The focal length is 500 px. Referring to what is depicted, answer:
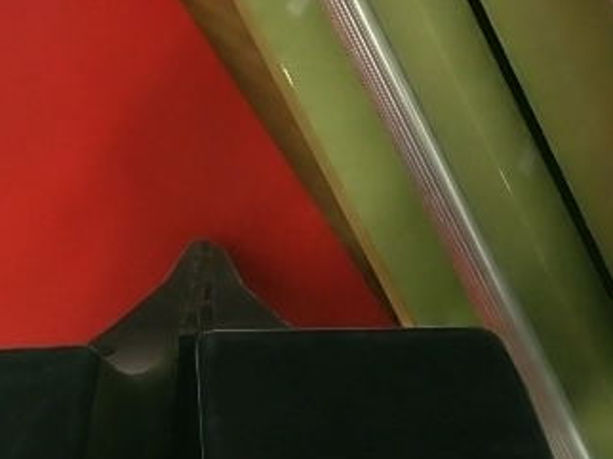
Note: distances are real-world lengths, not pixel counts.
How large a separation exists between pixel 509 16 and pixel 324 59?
71 mm

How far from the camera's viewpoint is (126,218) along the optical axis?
5.81 inches

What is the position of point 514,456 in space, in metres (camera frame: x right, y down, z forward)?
(0.011, 0.013, 0.031)

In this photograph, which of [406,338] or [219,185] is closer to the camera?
[406,338]

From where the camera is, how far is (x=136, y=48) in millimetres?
143

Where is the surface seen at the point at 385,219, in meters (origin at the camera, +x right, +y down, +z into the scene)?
(0.022, -0.003, 0.165)

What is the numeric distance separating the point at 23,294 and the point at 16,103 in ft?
0.189

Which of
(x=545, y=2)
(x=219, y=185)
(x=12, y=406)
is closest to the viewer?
(x=12, y=406)

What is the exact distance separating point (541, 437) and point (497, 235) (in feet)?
0.270

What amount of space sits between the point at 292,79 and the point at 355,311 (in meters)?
0.076

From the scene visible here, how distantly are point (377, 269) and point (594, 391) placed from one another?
7.3 cm

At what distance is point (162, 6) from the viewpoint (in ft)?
0.471

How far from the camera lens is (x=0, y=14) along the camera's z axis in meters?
0.132

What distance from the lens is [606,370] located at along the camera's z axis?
0.368 feet

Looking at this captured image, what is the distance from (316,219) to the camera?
162 millimetres

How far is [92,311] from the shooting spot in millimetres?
148

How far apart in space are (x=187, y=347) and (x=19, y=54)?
0.362ft

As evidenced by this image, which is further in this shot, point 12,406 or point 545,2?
point 545,2

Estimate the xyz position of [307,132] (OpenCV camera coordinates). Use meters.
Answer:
(-0.002, -0.031, 0.166)

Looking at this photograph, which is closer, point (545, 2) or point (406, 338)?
point (406, 338)

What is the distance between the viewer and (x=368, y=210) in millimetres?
163

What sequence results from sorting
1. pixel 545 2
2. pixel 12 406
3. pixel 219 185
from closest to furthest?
pixel 12 406, pixel 545 2, pixel 219 185

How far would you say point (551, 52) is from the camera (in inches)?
3.56
